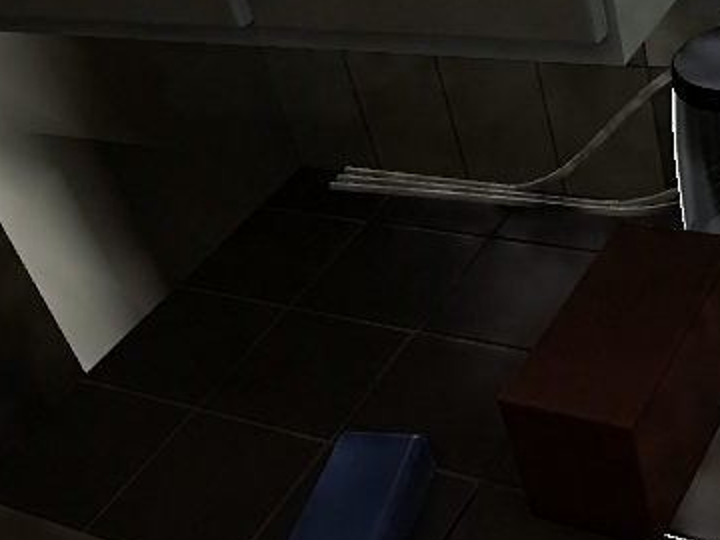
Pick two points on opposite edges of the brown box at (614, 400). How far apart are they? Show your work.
Actual size ≈ 26.0 cm
Endpoints: (554, 521), (698, 232)
Size in the image = sqrt((698 - 554)^2 + (521 - 232)^2) = 323 px
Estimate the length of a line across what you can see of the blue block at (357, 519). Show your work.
Actual size ≈ 8.4 cm
Endpoints: (309, 500), (407, 539)
Size in the image = sqrt((407 - 309)^2 + (539 - 500)^2) = 105 px
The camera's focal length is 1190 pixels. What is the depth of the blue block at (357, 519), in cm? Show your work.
Depth = focal length * actual size / size in the image = 1190 * 8.4 / 105 = 95.2 cm
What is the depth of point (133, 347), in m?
1.242
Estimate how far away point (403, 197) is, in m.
1.371
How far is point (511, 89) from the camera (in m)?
1.247
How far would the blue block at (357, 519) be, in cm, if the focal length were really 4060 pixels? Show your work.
Depth = focal length * actual size / size in the image = 4060 * 8.4 / 105 = 324.8 cm
